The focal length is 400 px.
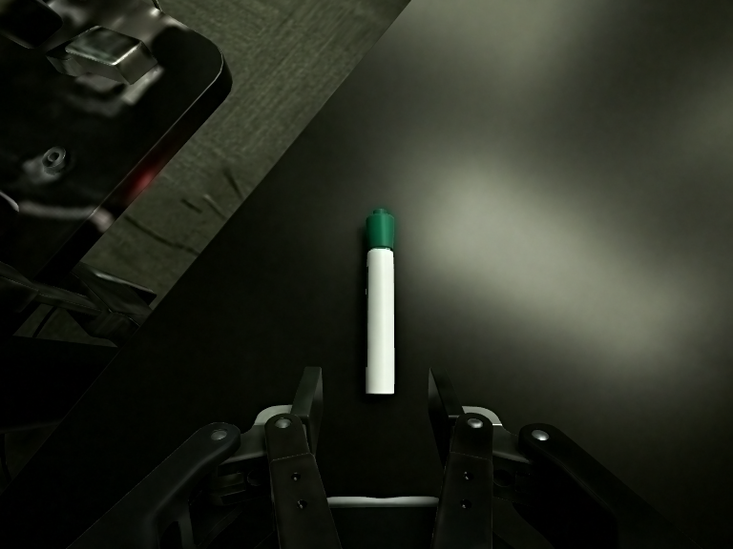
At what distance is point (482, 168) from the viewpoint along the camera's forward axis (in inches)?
11.61

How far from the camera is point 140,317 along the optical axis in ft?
0.96

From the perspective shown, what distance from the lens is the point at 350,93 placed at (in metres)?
0.31

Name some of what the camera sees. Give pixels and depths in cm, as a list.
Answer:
- green-capped white marker (381,333): 24.5 cm

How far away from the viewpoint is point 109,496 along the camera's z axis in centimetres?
23.9

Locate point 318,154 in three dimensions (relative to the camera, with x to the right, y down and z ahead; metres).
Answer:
(-0.036, -0.089, 0.299)

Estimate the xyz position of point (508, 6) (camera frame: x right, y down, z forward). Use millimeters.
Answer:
(119, -225, 335)

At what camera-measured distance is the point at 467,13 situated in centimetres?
33.3

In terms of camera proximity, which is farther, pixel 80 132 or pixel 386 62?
pixel 386 62

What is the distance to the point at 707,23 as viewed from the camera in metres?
0.33

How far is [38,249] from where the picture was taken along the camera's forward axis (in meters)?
0.23

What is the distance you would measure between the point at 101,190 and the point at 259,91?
1072 mm

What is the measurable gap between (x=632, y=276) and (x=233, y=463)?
0.27 m

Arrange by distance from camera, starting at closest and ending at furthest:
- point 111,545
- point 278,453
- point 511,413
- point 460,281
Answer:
point 111,545
point 278,453
point 511,413
point 460,281

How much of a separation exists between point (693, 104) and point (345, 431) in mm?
354

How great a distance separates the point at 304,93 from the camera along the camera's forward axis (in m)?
1.18

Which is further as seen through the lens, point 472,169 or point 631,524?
point 472,169

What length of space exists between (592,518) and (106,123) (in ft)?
1.02
